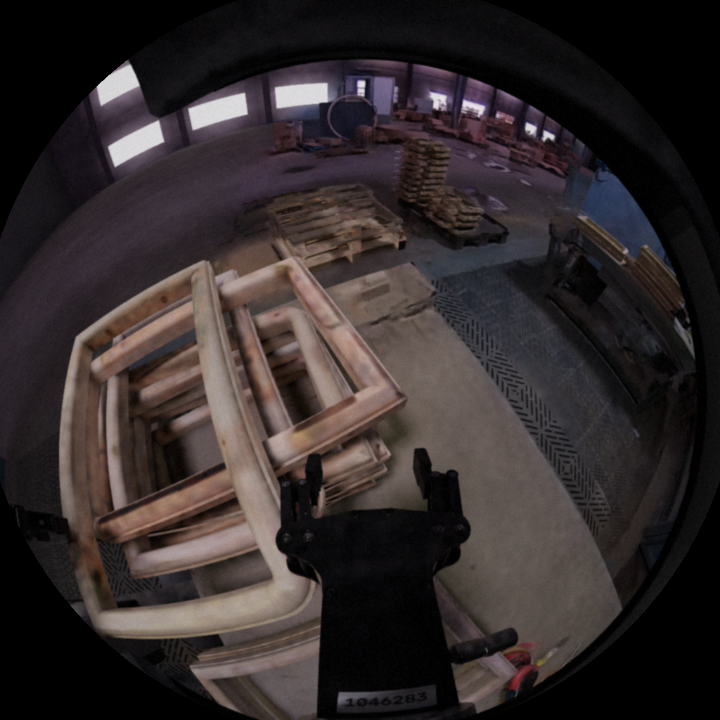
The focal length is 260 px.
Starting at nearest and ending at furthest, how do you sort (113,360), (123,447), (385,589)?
(385,589), (123,447), (113,360)

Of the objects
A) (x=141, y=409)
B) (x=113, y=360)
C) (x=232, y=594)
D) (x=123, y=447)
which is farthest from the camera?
(x=141, y=409)

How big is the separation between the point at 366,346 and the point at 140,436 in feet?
1.669

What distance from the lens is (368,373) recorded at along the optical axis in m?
0.290

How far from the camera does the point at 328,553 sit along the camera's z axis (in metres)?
0.090

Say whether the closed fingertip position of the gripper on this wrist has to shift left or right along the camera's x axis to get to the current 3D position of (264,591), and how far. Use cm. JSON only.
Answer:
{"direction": "left", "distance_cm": 7.8}

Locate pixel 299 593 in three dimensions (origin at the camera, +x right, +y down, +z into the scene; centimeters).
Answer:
(-4.5, 17.4, 13.6)

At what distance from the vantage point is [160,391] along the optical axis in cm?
40.1

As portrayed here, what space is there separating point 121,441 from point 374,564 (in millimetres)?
426

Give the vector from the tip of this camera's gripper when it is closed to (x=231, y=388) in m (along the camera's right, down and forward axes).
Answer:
(-0.133, -0.042, 0.073)

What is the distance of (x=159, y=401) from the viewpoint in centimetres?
41.6

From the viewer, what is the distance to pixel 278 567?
0.146 m

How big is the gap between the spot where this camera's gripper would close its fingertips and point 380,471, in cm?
24.8

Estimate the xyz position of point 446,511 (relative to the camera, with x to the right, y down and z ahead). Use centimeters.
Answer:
(5.0, 8.7, 12.8)

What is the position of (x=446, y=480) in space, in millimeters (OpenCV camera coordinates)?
(51, 71, 138)

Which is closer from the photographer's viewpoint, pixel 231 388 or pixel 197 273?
pixel 231 388

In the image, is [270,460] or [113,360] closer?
[270,460]

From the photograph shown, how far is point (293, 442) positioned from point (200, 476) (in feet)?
0.360

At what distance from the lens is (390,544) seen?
9.4 centimetres

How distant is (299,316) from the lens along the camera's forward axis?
43.9 centimetres

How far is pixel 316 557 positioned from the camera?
0.288 ft

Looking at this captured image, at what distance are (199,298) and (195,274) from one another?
0.068m

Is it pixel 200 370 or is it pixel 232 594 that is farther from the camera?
pixel 200 370

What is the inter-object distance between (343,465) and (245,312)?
286mm

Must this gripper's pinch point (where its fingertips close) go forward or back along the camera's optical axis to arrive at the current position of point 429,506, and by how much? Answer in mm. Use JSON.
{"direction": "back", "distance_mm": 31}

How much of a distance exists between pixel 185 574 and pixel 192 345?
997 millimetres

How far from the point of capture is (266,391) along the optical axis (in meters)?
0.319
